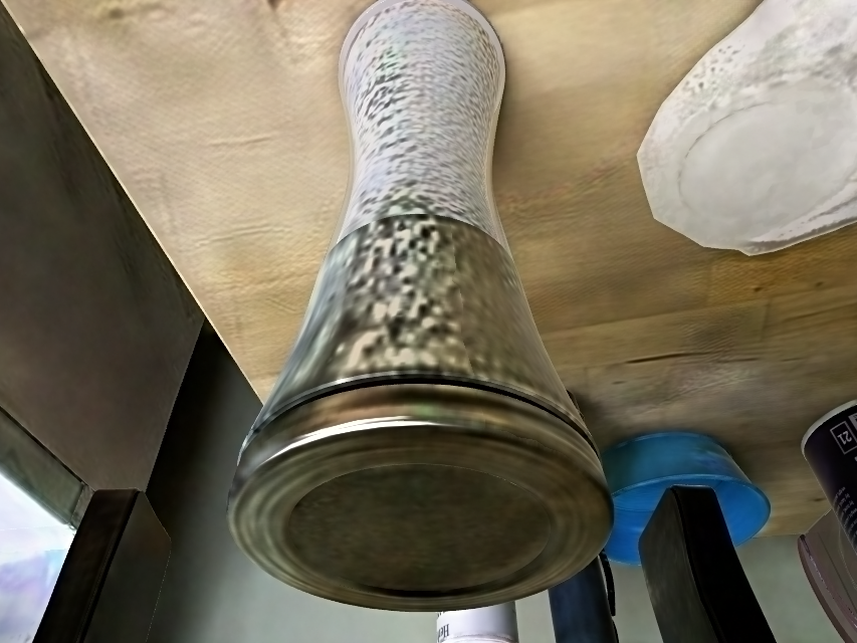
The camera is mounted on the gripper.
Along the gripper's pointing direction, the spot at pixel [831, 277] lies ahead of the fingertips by 0.167 m.
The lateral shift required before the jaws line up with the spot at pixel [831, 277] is 0.208 m to the right.
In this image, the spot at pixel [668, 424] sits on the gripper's right.
